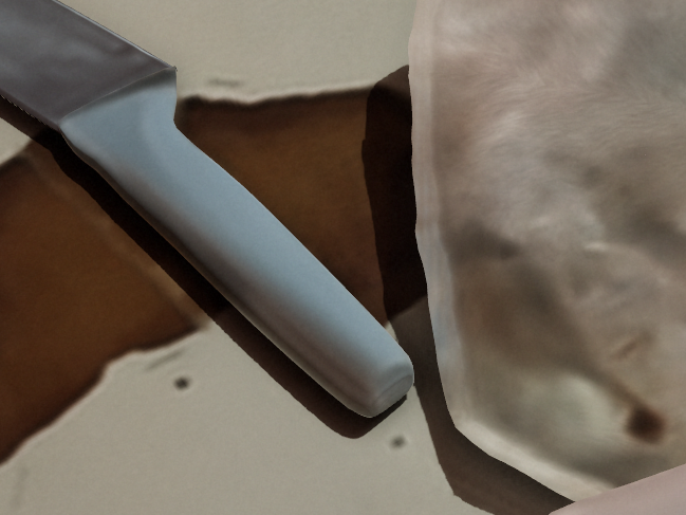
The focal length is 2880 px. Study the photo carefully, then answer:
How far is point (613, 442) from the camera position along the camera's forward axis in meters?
0.666

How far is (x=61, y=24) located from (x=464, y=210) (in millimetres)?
150

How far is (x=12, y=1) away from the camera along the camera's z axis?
794mm

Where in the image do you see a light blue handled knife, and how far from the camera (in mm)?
[130, 107], 761 mm

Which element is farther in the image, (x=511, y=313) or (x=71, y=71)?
(x=71, y=71)

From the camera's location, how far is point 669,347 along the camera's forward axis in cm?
65.3

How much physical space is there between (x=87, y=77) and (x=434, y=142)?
112 mm

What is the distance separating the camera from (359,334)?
71.1cm

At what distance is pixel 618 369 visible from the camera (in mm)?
662

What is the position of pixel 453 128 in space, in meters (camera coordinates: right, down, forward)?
(0.027, -0.032, 0.707)

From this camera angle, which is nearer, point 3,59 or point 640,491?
point 640,491

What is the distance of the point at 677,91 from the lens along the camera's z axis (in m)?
0.660

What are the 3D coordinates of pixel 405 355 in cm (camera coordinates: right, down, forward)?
(1.5, 2.4, 71.0)

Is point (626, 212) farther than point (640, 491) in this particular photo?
Yes

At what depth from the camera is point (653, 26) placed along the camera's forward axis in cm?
66.8

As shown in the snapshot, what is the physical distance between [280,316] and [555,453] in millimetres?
83

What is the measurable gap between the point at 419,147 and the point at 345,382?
0.063 metres

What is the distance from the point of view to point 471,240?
2.279 ft
